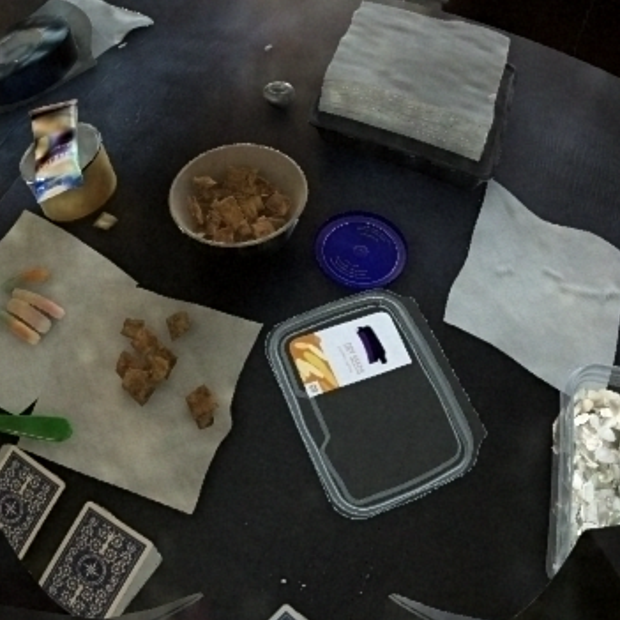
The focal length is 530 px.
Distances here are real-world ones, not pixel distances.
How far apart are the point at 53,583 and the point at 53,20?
0.70 m

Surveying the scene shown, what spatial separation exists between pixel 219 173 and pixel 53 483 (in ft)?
0.99

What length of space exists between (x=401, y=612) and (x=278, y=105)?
54.0 cm

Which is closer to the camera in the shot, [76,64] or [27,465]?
[27,465]

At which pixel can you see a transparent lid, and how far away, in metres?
(419,437), 0.391 metres

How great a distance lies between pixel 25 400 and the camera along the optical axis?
39.9 centimetres

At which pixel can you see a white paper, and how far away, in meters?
[166, 447], 0.383 meters

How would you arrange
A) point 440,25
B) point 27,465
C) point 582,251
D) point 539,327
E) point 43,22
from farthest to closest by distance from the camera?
point 43,22 → point 440,25 → point 582,251 → point 539,327 → point 27,465

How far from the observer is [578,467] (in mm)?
351

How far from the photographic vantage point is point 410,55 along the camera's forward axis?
0.49 metres

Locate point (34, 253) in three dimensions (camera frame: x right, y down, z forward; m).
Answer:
(-0.267, -0.062, 0.470)

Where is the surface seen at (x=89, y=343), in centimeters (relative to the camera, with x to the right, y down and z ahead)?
(-18.8, 2.5, 42.5)

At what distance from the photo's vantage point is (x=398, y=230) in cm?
48.2

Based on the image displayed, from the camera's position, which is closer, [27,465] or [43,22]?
[27,465]

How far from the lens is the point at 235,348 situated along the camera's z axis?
0.42 meters

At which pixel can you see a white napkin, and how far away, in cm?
[537, 279], 46.9 cm

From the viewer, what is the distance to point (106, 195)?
498mm

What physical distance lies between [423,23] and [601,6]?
2.737 feet

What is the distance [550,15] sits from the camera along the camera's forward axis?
3.527 feet

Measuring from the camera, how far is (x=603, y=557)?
0.143ft
